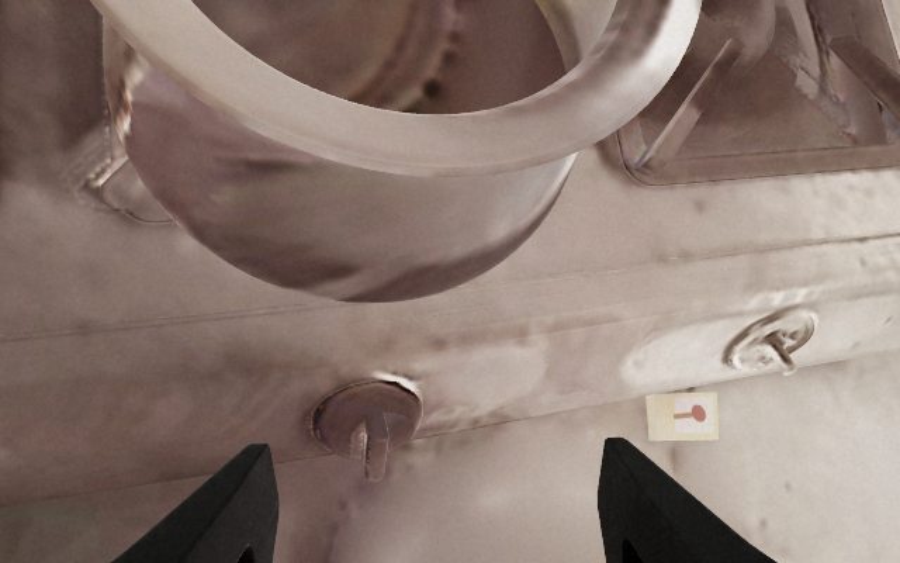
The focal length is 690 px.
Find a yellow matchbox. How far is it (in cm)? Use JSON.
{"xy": [691, 414], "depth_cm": 45.6}
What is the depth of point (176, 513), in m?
0.082
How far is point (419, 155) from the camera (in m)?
0.153
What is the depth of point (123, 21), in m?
0.141
